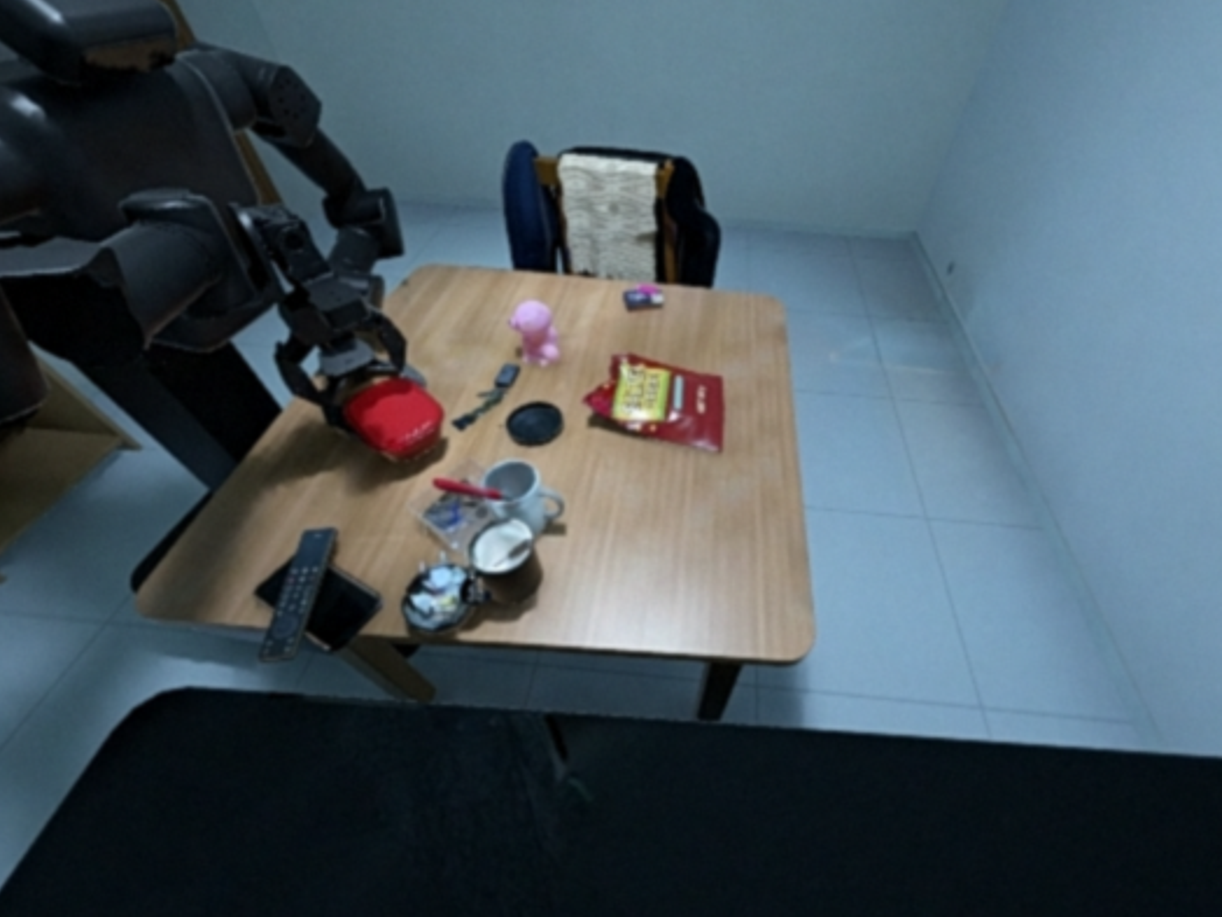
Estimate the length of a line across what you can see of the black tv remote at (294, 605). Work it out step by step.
True span ≈ 18.1 cm
Edges: (274, 662), (323, 527)
Span in pixels = sqrt((323 - 274)^2 + (662 - 527)^2) = 144 px
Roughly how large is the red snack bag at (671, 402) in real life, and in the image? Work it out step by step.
True span ≈ 22.9 cm
Edges: (601, 385), (725, 416)
Span in pixels = sqrt((725 - 601)^2 + (416 - 385)^2) = 128 px
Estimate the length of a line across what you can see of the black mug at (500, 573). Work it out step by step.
True span ≈ 11.1 cm
Edges: (497, 520), (502, 604)
Span in pixels = sqrt((502 - 497)^2 + (604 - 520)^2) = 84 px
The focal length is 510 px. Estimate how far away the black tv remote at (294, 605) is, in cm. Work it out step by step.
Depth = focal length * true span / span in pixels = 510 * 18.1 / 144 = 64.1 cm
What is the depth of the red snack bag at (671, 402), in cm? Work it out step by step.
Depth = focal length * true span / span in pixels = 510 * 22.9 / 128 = 91.2 cm
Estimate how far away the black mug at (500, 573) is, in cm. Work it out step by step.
Depth = focal length * true span / span in pixels = 510 * 11.1 / 84 = 67.4 cm
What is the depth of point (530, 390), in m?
0.968
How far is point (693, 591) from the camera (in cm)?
71.3
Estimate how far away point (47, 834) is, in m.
0.544
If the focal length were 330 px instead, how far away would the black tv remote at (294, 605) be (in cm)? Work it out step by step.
Depth = focal length * true span / span in pixels = 330 * 18.1 / 144 = 41.5 cm
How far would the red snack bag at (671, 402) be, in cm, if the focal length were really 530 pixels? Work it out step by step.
Depth = focal length * true span / span in pixels = 530 * 22.9 / 128 = 94.8 cm
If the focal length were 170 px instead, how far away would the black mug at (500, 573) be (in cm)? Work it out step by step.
Depth = focal length * true span / span in pixels = 170 * 11.1 / 84 = 22.5 cm
